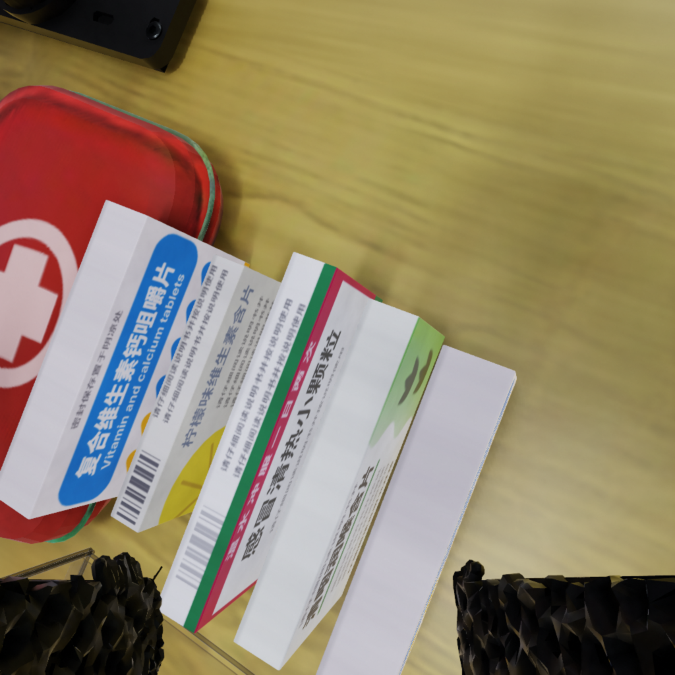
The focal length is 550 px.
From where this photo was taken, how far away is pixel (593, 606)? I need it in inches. 1.6 in.
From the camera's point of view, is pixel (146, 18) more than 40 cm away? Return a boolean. False
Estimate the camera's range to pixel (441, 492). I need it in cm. 15.4 cm.
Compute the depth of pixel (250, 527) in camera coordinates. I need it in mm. 196 mm.
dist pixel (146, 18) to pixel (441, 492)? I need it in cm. 28.0 cm.
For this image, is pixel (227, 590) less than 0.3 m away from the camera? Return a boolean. True
